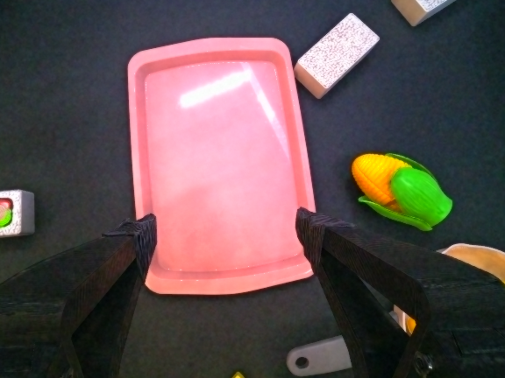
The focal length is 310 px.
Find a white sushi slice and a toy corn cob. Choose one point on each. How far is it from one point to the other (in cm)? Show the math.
White sushi slice: at (8, 215), depth ≈ 25.4 cm
Toy corn cob: at (412, 193), depth ≈ 23.4 cm
Gap in the image plane ≈ 31.6 cm
Depth gap = 25.4 - 23.4 = 2.0 cm
Total distance = sqrt(gap in the image plane^2 + depth gap^2) = sqrt(31.6^2 + 2.0^2) = 31.7 cm
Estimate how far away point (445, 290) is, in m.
0.07
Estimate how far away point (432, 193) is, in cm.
23.6
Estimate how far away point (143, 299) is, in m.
0.27
